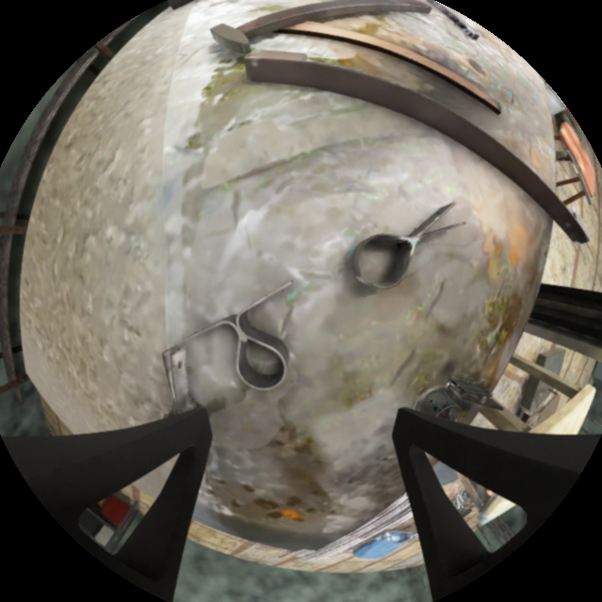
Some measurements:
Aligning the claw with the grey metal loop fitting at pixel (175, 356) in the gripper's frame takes 10.4 cm to the left and 1.5 cm down.
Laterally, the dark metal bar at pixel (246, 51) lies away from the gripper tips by 5.5 cm to the left.
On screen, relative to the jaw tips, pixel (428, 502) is lower.
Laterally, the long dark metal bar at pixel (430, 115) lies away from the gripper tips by 11.4 cm to the right.
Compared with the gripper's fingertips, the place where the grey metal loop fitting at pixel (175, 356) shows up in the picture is higher.
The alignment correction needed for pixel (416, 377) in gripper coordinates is 10.3 cm to the right and 4.1 cm down.
